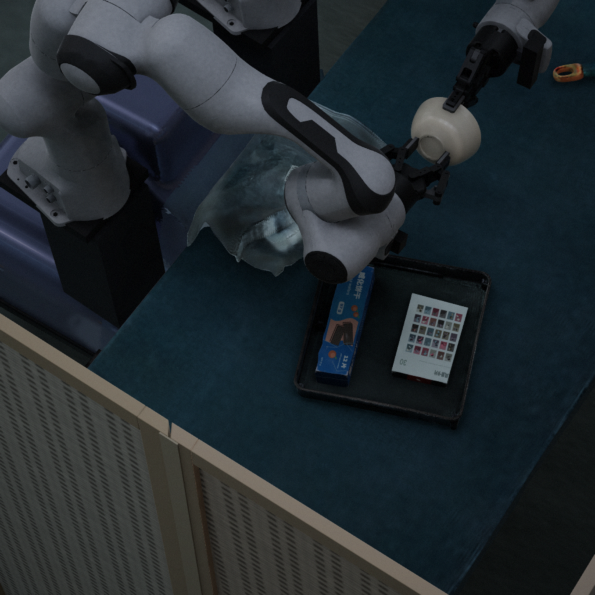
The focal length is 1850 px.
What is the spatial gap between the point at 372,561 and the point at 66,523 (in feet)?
2.537

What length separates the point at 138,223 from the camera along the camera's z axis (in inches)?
130.21

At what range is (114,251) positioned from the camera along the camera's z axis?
3.288 meters

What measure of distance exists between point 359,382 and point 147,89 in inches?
27.00

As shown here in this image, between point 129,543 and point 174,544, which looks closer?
point 174,544

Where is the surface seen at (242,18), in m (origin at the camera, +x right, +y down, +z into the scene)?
(-0.100, -0.506, 3.360)

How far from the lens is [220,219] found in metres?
3.144

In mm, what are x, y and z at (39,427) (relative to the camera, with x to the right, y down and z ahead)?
(-311, 157, 2232)

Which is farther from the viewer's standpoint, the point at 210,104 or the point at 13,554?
the point at 13,554

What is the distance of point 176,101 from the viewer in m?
2.617

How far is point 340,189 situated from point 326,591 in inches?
30.98

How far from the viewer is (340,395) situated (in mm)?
3002

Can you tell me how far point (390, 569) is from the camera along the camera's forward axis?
1.849m

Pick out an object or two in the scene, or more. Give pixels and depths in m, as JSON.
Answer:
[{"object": "lint roller", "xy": [576, 74], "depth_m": 3.308}, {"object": "beige bowl", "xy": [436, 126], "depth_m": 2.945}, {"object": "white box", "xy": [436, 343], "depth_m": 3.062}, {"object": "blue cookie box", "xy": [332, 371], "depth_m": 3.012}]

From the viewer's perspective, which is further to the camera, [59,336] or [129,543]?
[59,336]

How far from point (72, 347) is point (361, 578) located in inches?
74.58

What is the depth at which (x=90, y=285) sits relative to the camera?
340.7 cm

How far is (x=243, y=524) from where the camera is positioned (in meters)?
2.043
